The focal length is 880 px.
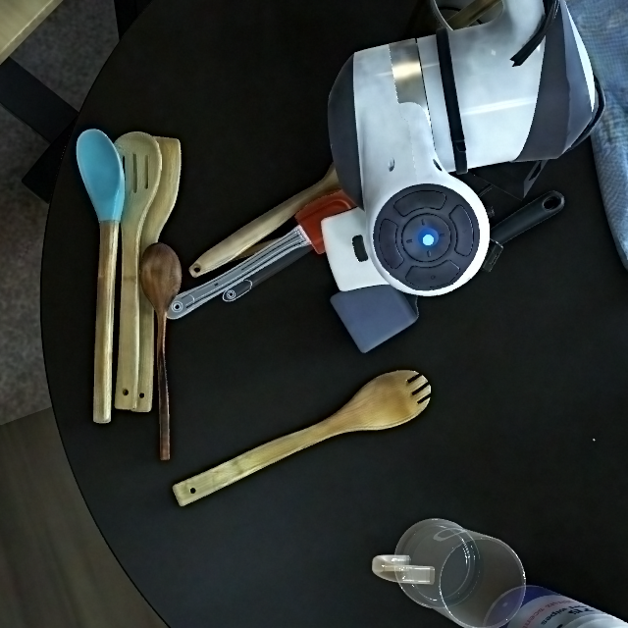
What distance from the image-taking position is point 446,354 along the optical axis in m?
0.990

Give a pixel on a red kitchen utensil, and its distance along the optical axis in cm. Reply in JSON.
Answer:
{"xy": [304, 217], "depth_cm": 95.9}

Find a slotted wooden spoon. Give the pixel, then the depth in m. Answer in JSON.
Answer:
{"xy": [129, 372], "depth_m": 0.916}

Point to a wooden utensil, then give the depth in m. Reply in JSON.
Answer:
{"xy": [394, 408], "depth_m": 0.966}

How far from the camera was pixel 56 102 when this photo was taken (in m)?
1.640

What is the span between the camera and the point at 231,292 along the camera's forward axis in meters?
0.962

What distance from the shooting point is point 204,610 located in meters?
0.909

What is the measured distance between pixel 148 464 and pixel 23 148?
0.995m

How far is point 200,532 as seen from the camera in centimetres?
92.0

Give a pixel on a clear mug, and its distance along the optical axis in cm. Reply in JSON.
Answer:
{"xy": [462, 590], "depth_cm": 93.5}

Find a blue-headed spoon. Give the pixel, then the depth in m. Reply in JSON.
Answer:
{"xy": [106, 192], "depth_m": 0.936}

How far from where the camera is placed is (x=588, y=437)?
1002mm

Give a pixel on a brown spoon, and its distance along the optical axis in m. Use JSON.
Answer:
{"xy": [161, 269], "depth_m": 0.926}

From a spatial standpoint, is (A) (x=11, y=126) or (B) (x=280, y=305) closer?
(B) (x=280, y=305)

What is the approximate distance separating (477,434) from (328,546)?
20.7cm

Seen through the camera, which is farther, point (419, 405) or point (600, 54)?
point (600, 54)

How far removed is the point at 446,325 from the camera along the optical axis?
995 mm

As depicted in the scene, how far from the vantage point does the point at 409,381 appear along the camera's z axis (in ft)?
3.211

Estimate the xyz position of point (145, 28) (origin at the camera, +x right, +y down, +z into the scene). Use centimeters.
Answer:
(-18.9, -32.1, 99.0)

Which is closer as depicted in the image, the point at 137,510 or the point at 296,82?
the point at 137,510

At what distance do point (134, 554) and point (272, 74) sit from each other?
549 millimetres

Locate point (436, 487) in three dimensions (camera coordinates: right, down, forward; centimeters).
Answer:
(13.4, 19.0, 96.6)

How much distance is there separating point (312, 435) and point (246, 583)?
0.168m
